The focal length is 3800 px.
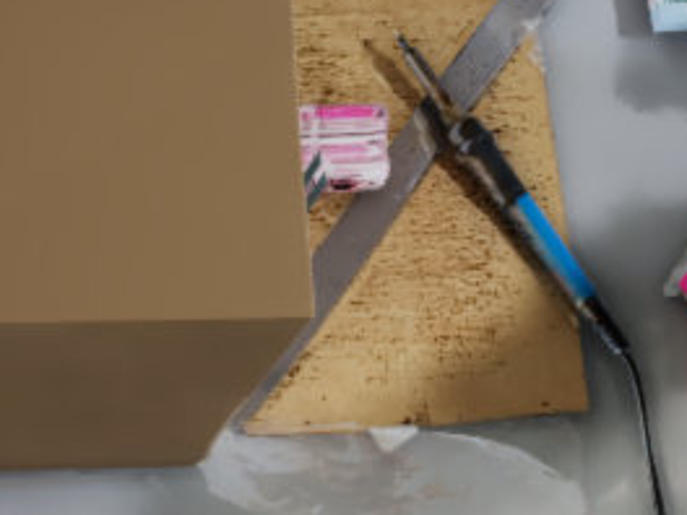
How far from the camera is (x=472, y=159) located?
6.828 ft

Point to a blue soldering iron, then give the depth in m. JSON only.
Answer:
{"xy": [464, 141], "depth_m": 2.082}

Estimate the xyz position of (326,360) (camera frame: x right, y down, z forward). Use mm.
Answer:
(-9, 55, 2041)

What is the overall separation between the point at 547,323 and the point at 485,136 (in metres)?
0.109

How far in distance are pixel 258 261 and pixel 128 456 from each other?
25.7 centimetres

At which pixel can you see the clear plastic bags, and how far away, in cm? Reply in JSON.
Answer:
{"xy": [396, 469], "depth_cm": 200.4}

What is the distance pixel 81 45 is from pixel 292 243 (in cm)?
14.0

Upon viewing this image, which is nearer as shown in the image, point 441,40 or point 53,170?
point 53,170

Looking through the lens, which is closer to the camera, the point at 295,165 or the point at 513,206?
the point at 295,165

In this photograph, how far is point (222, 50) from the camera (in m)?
1.795

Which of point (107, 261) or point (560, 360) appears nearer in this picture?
point (107, 261)

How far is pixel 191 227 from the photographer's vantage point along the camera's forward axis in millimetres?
1756

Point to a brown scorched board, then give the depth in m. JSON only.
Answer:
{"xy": [446, 326], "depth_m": 2.057}

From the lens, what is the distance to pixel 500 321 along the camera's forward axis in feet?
6.763

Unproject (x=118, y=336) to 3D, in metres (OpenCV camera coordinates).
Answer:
(-0.104, 0.037, 1.757)

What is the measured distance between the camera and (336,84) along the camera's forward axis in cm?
211.0

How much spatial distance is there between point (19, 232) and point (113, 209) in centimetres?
4.5

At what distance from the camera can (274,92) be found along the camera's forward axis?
1.789 m

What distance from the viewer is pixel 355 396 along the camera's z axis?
2034 mm

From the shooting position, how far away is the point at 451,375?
2045mm
